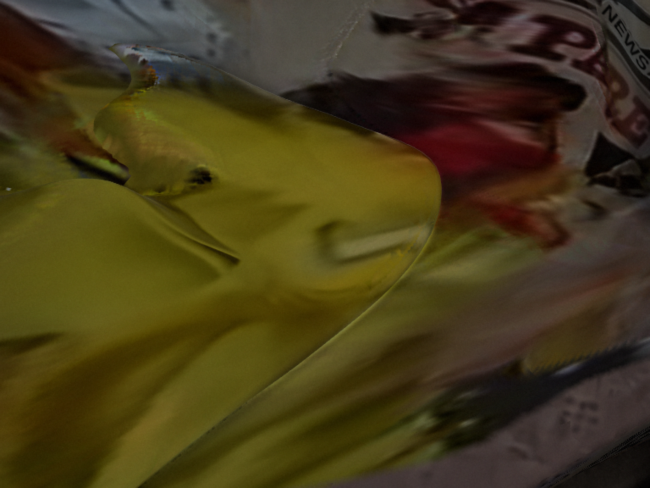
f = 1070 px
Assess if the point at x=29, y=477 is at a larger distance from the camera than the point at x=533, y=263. No
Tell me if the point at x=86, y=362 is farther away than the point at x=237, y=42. No
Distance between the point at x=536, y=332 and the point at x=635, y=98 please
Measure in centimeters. About 21.0 cm
